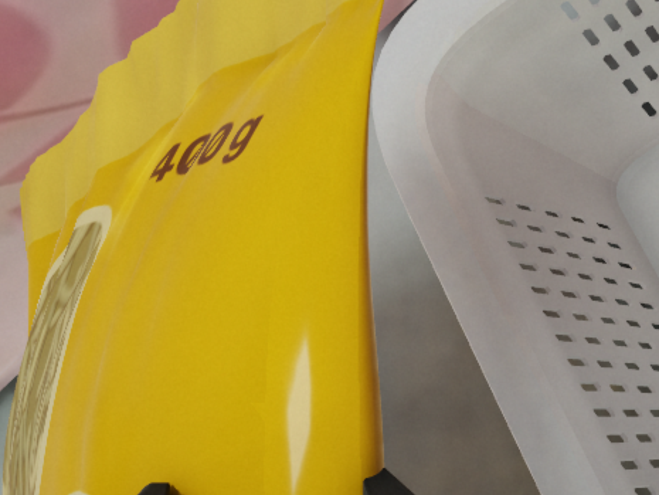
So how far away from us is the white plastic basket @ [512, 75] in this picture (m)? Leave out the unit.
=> 0.359
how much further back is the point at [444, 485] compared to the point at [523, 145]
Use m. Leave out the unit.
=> 0.057
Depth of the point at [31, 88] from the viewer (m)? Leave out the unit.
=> 0.364
